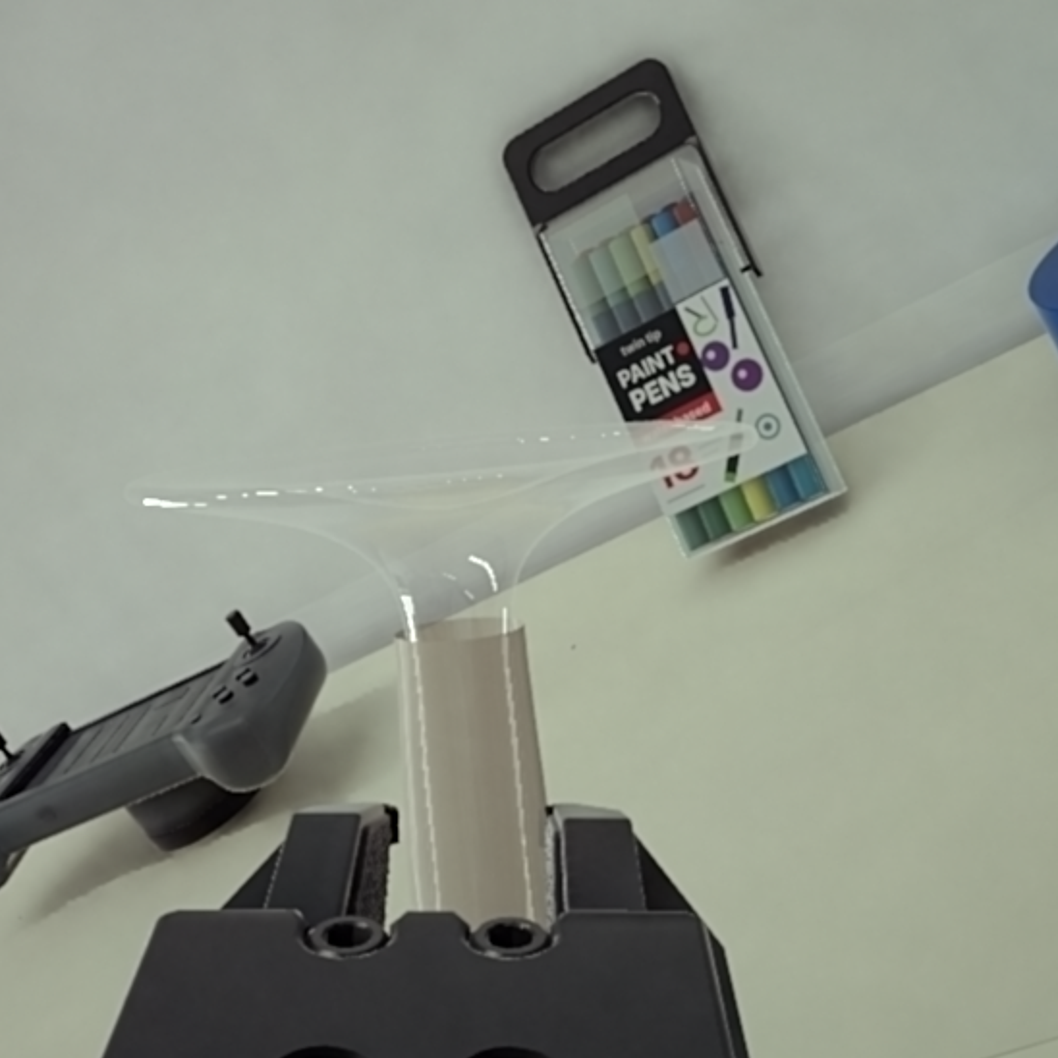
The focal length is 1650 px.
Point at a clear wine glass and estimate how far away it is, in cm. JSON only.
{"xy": [468, 726], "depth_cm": 17.8}
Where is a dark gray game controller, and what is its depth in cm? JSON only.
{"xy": [178, 726], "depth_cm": 69.4}
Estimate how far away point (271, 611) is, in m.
0.85
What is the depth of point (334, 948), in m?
0.10
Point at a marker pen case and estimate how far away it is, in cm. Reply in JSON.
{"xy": [715, 333], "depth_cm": 65.7}
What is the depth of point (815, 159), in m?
0.69
